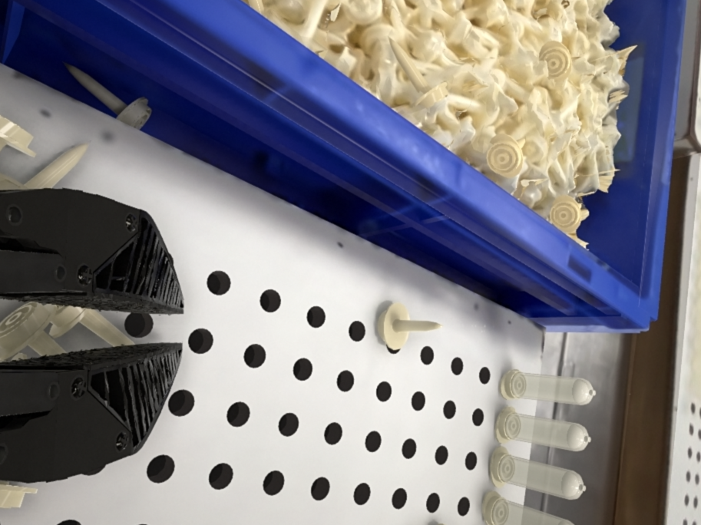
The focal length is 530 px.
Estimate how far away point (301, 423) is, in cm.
23.6
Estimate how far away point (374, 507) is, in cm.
25.7
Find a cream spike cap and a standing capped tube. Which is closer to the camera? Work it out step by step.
Cream spike cap: pixel (11, 339), depth ≈ 16.0 cm
Standing capped tube: pixel (499, 471), depth ≈ 30.5 cm
Compare the depths: 16.0 < 30.5
Closer to the camera: cream spike cap
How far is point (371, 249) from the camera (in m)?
0.268
